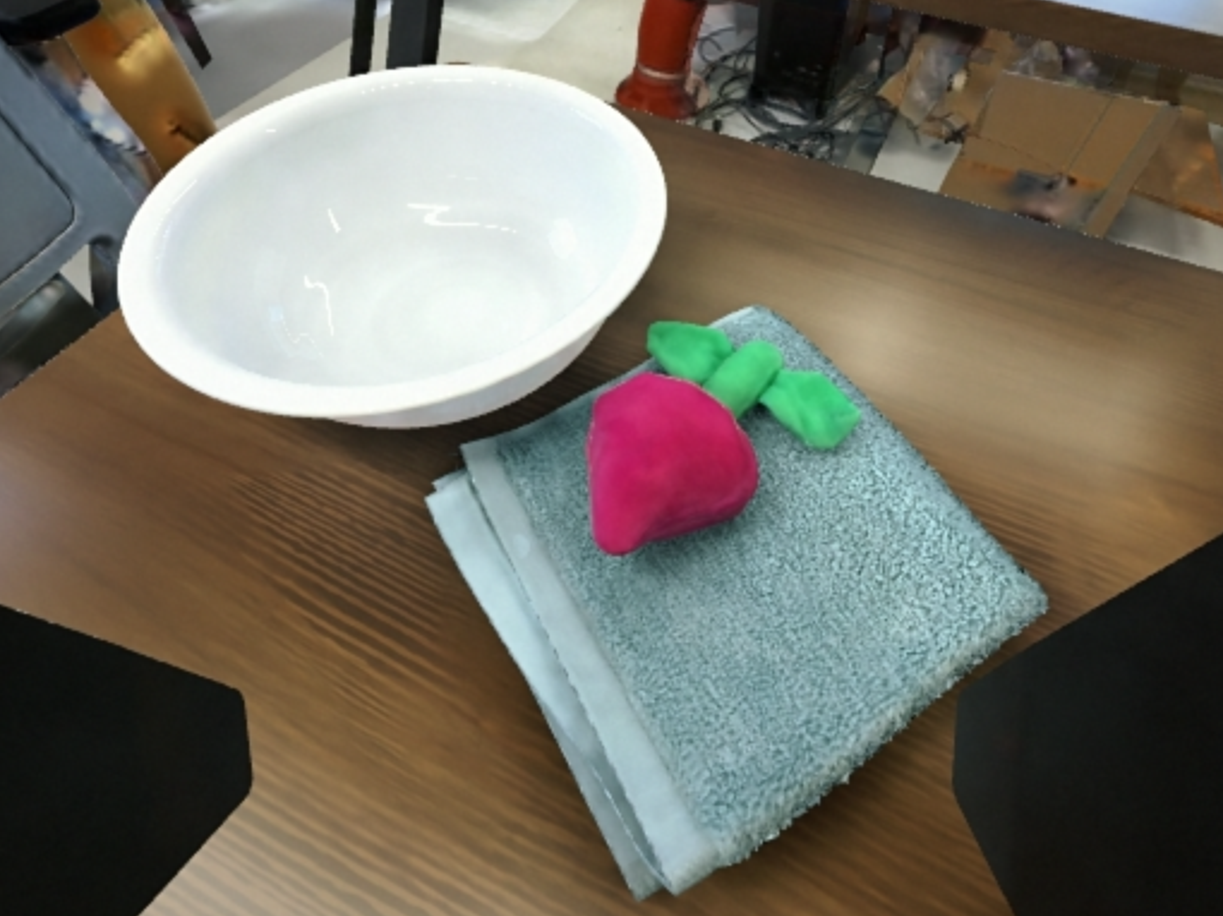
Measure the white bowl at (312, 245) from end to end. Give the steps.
Actual size ≈ 20.2 cm
Endpoints: (122, 245), (657, 245)
Size in the image = 657 − 122 = 535 px
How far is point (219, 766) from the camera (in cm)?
7.0
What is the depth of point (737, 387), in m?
0.27
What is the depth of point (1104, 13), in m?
0.26
